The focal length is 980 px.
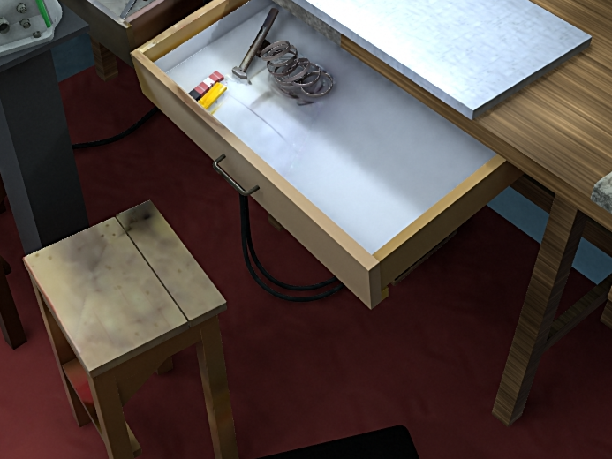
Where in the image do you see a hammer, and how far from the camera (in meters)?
(262, 30), 1.910 meters

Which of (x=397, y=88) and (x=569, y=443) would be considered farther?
(x=569, y=443)

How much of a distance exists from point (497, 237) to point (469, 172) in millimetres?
973

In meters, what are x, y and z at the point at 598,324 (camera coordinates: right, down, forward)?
(0.730, 0.237, 2.442)

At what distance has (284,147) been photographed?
1769 mm

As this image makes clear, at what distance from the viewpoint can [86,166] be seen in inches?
110.15

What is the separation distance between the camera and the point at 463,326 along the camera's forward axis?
2.433 m

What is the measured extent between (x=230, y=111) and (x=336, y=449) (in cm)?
82.4

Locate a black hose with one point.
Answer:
[135, 127]

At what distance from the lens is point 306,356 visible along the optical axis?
2.365m

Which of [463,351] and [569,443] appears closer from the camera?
[569,443]

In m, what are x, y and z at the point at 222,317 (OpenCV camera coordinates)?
(-0.208, 0.220, 2.441)

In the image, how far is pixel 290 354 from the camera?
2.368 meters

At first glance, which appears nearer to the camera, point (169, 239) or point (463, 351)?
point (169, 239)

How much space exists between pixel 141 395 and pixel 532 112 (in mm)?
1159

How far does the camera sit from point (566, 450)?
220.2cm

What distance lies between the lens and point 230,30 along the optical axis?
1.965 metres

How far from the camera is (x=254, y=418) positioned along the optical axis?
224.5 centimetres

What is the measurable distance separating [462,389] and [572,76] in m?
0.889

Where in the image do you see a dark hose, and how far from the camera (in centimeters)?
[252,250], 250.1 centimeters
